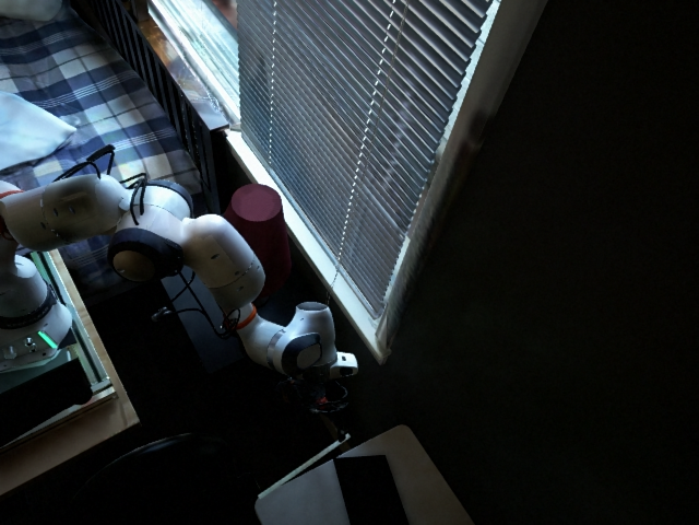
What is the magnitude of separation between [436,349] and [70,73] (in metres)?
1.654

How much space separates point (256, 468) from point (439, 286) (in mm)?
1235

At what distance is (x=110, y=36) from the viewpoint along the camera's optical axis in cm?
233.4

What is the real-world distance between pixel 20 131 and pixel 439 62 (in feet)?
4.726

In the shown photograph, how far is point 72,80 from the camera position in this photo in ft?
6.277

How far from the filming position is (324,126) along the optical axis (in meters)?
1.158

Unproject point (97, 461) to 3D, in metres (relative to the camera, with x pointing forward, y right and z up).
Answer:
(1.857, -0.863, -0.680)

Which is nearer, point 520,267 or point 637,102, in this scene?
point 637,102

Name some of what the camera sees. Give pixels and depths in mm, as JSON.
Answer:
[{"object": "black rectangular panel", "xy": [371, 474], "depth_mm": 1310}]

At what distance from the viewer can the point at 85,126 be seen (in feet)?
5.921

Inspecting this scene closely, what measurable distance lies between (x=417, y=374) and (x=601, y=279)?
621mm

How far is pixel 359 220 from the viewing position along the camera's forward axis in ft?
3.900

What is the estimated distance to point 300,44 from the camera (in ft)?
3.657

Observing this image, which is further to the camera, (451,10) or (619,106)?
(451,10)

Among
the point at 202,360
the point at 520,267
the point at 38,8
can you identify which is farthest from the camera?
the point at 38,8

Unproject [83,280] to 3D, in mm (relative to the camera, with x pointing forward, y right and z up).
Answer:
(1681, -825, -56)

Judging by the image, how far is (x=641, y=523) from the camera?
803 mm

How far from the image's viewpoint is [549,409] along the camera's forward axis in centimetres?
88.1
